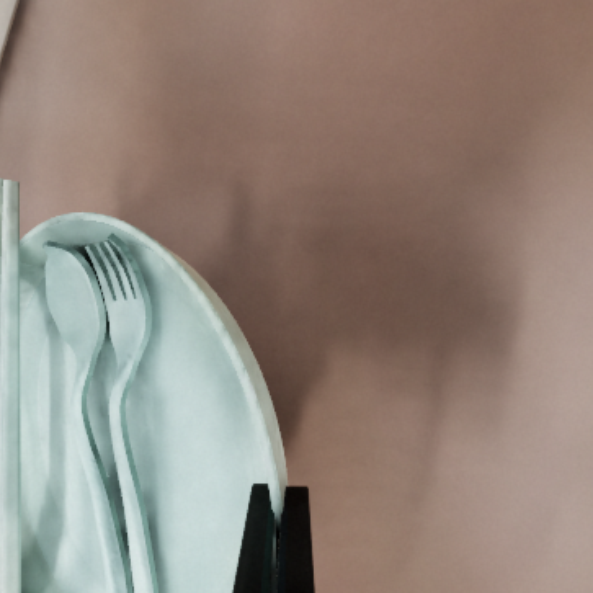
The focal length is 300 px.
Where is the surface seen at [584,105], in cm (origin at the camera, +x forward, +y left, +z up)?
(9.7, -9.7, 6.5)

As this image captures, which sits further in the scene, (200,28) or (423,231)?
(200,28)

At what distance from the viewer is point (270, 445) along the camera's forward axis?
78 millimetres

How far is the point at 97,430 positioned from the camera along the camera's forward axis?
0.144 meters

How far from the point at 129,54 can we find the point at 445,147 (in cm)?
21.7

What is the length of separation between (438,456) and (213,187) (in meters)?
0.168

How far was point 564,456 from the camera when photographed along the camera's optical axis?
0.366 feet

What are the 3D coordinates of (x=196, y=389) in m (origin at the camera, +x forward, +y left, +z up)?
(0.114, 0.036, -0.032)

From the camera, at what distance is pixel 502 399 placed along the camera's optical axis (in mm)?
118

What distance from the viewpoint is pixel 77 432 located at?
0.426 ft

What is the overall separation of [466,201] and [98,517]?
19.5cm

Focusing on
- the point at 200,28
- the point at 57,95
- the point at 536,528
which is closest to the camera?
the point at 536,528

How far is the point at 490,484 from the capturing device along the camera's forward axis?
12.3cm

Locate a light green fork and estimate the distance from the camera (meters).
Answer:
(131, 343), 0.123 meters

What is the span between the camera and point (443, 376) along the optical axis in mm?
126

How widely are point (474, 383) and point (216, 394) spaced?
0.316 ft

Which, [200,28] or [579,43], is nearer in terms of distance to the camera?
[579,43]

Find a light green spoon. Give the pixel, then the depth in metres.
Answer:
(71, 275), 0.133 metres

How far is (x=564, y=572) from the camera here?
0.116 m
